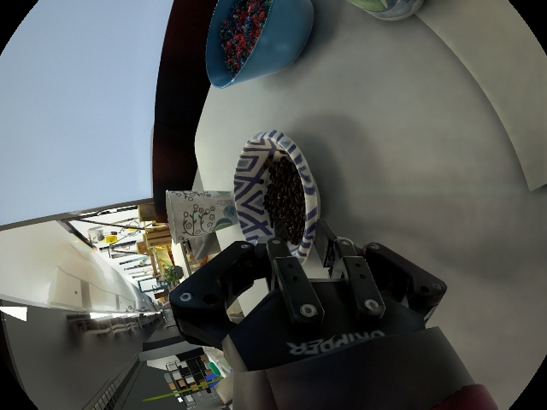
How far is it, along the gripper's heading, from the fingertips to the paper cup at (200, 220)?
1) 24.1 centimetres
2) 83.9 centimetres
3) 45.0 centimetres
4) 12.9 centimetres
4)
How far forward, along the gripper's axis, is the blue bowl at (282, 19) from the tips of the jaws?
2.0 centimetres
Report the distance the coffee bean at (282, 200) lies ahead of the fingertips along the gripper's heading.
1) 5.6 centimetres
2) 8.0 centimetres
2)
Which way is the paper cup at (200, 220) from the gripper, left or right?
1) right
2) left
2)
Estimate the left/right move needed to align the gripper with the blue bowl at (282, 19).
Left: 1.1 centimetres
Tell me whether the spot at pixel (297, 59) is left or right of the end effector.
1) right
2) left
1)
Looking at this frame, how far are the fingertips from the spot at pixel (369, 43)?
1) 31.6 centimetres
2) 16.6 centimetres
3) 8.7 centimetres
2)
What is the forward (approach-axis) distance from the jaw tips to the spot at pixel (297, 59)?
1) 8.1 centimetres
2) 16.2 centimetres
1)
